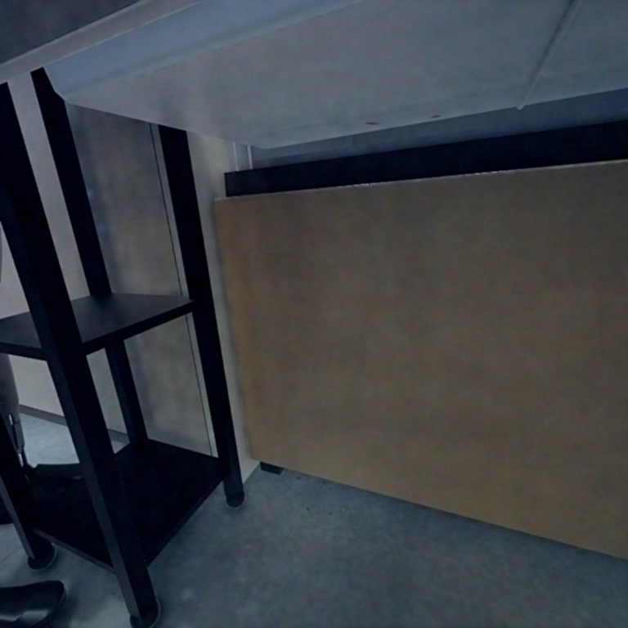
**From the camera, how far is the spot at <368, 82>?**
258 mm

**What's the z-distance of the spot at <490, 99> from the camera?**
330 mm

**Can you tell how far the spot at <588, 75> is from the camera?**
283 mm

